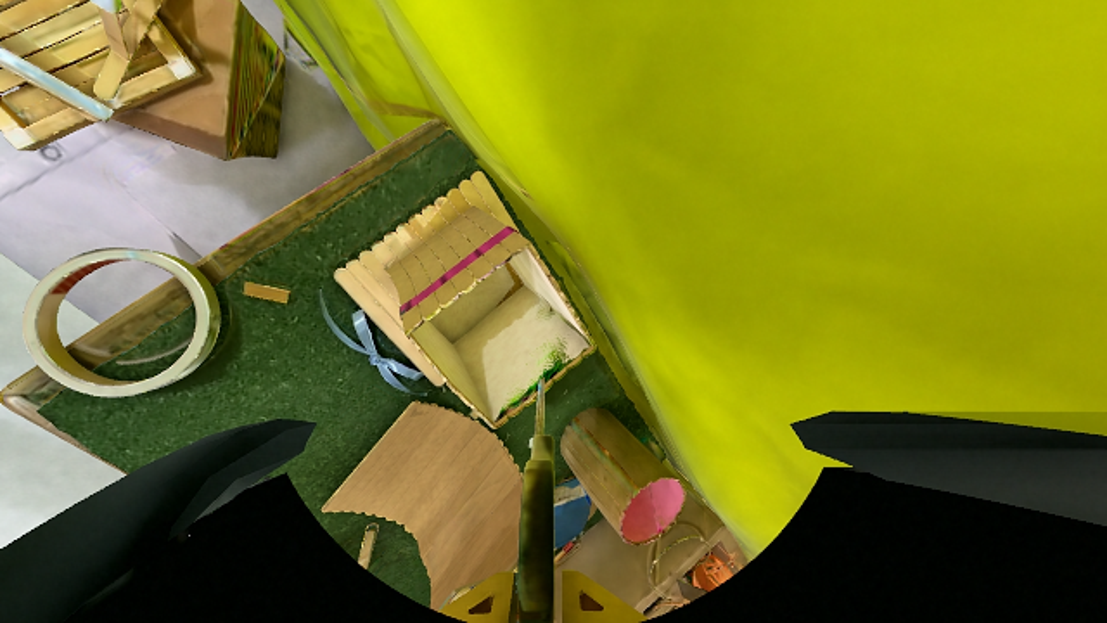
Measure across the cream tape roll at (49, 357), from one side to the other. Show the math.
True size ~ 8.6 cm
Edge pixels: (121, 247), (121, 396)
Apparent size = 396 - 247 = 149 px
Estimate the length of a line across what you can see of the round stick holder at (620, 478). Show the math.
True size ~ 6.3 cm
Edge pixels: (593, 501), (646, 448)
Apparent size = sqrt((646 - 593)**2 + (501 - 448)**2) = 75 px
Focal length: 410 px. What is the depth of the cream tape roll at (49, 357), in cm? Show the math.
Depth = focal length * true size / apparent size = 410 * 8.6 / 149 = 23.7 cm
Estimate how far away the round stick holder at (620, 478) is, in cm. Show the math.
Depth = focal length * true size / apparent size = 410 * 6.3 / 75 = 34.4 cm
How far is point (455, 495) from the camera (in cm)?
35.6
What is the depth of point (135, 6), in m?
0.252
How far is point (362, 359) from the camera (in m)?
0.310
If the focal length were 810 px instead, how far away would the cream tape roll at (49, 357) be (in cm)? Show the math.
Depth = focal length * true size / apparent size = 810 * 8.6 / 149 = 46.8 cm
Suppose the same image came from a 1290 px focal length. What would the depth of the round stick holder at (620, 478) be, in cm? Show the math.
Depth = focal length * true size / apparent size = 1290 * 6.3 / 75 = 108.4 cm
